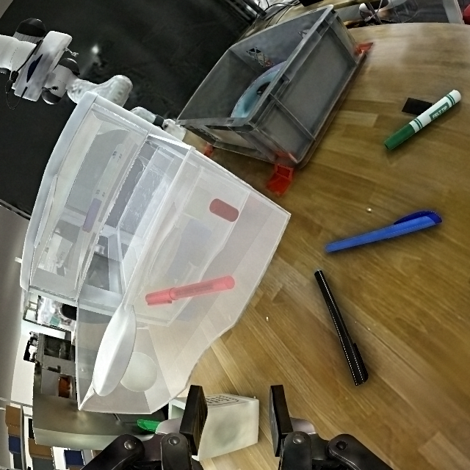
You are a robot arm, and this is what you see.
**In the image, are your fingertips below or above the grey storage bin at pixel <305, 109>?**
Below

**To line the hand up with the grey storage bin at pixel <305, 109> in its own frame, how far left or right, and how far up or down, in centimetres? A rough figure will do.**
10cm to the right, then 26cm up

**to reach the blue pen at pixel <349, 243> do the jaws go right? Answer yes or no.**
Yes

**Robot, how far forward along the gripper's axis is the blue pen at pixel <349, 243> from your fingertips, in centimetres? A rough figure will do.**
13cm

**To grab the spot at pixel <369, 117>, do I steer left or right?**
Right

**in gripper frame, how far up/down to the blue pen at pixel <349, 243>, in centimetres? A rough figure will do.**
8cm up

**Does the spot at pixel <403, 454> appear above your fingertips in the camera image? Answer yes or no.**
No

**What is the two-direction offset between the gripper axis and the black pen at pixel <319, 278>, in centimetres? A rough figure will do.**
9cm to the right, then 3cm up

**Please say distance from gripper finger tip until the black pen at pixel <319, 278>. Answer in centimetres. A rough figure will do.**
17cm

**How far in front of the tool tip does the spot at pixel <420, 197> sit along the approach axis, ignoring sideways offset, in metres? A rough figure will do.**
0.09m

